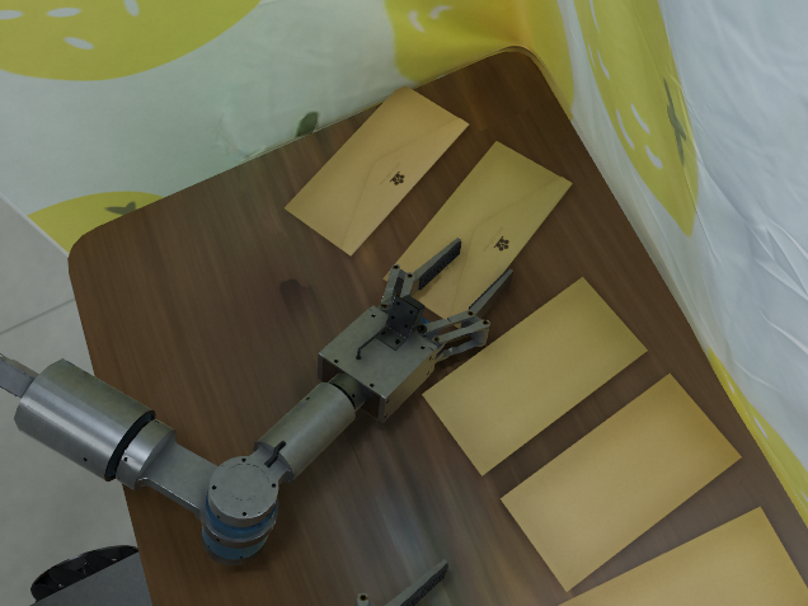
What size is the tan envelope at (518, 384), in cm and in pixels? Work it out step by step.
Physical size ~ 21.0 cm
Edges: (452, 434), (614, 313)
Apparent size = sqrt((614 - 452)**2 + (434 - 313)**2) = 202 px
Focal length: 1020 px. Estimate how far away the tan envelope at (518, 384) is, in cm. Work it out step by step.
Depth = focal length * physical size / apparent size = 1020 * 21.0 / 202 = 106.0 cm
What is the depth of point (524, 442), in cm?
101.2
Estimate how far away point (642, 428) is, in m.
1.002
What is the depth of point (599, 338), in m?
1.051
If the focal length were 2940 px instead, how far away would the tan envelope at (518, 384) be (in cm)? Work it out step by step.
Depth = focal length * physical size / apparent size = 2940 * 21.0 / 202 = 305.6 cm
